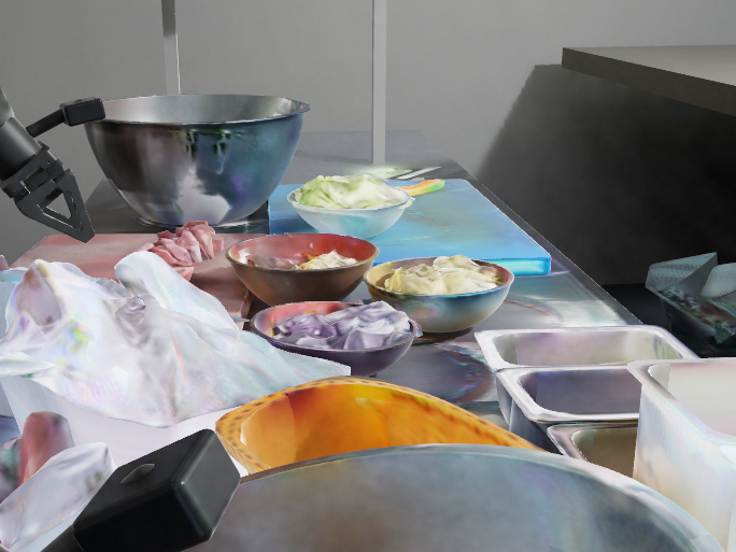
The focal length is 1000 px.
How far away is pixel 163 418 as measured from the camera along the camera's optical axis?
2.348ft

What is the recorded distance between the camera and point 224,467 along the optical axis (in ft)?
1.05

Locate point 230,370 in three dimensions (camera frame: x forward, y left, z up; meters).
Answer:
(0.775, 0.107, -0.074)

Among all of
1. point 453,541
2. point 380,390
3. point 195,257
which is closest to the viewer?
point 453,541

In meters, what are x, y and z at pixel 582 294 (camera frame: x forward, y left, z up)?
(1.243, -0.262, -0.023)

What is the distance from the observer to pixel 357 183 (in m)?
1.38

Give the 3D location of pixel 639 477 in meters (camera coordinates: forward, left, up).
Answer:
(0.591, -0.159, -0.118)

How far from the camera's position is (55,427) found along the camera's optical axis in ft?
2.00

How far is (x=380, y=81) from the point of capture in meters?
2.06

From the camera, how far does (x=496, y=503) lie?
475 mm

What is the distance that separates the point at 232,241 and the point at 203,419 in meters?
0.67

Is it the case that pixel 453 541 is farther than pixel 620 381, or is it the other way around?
pixel 620 381

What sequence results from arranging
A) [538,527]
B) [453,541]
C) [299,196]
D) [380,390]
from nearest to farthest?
[538,527] < [453,541] < [380,390] < [299,196]

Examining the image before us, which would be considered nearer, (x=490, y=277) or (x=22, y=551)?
(x=22, y=551)

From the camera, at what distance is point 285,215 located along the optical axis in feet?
5.07

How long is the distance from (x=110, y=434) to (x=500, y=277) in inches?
22.24

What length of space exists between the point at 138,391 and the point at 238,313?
1.212 ft

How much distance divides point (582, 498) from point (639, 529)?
0.116 feet

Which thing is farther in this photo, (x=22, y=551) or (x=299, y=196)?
(x=299, y=196)

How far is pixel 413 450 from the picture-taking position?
19.43 inches

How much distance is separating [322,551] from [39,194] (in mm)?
648

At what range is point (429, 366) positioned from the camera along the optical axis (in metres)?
1.01

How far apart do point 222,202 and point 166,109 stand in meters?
0.32
